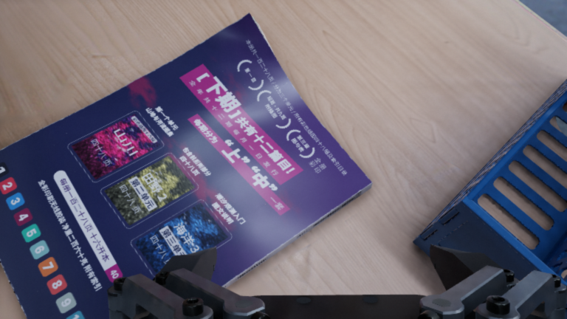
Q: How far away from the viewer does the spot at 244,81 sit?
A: 39.0 centimeters
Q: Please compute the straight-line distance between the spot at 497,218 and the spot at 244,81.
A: 24.4 centimeters
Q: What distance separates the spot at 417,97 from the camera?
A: 42.3 centimeters
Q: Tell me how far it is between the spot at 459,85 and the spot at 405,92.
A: 5.7 centimeters
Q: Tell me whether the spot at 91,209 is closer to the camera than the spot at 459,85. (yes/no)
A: yes
